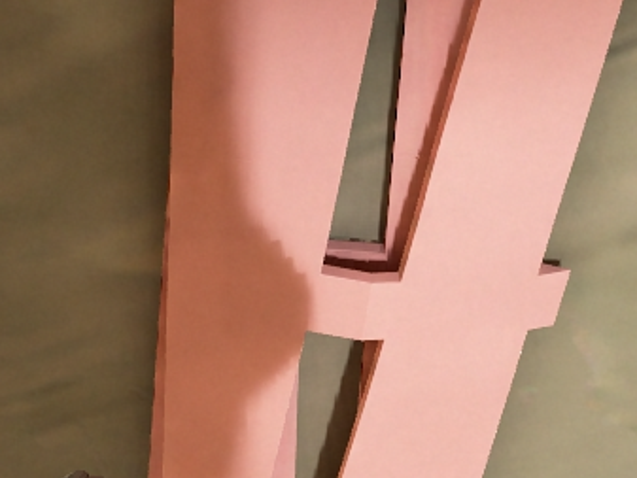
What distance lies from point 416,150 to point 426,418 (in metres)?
0.046

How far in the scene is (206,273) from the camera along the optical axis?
194 mm

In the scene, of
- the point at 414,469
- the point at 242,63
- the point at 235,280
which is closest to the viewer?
the point at 242,63

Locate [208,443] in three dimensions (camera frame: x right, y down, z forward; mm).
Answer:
(-15, 28, 218)

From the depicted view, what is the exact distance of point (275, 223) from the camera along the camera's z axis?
186 mm

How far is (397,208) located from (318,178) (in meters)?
0.014

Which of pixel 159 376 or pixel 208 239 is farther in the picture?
pixel 159 376

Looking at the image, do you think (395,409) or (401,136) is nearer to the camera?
(401,136)

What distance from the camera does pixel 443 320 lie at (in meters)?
0.198

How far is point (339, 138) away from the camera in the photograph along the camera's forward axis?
0.176 metres

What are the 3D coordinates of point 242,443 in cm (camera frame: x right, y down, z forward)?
(-1.0, 2.8, 21.7)

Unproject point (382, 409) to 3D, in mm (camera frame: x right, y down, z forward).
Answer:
(9, 23, 209)

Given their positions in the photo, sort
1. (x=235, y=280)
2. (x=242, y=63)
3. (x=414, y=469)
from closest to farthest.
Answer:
1. (x=242, y=63)
2. (x=235, y=280)
3. (x=414, y=469)

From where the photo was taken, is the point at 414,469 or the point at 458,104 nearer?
the point at 458,104

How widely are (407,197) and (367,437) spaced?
0.041 m

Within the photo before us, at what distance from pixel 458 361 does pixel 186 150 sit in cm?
4.9

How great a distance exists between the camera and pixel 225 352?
203 millimetres

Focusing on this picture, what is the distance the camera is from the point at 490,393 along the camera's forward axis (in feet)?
0.692

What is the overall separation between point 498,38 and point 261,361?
0.194 ft

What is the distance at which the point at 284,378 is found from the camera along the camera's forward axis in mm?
205

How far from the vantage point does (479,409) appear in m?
0.213

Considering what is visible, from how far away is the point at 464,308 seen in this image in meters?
0.197
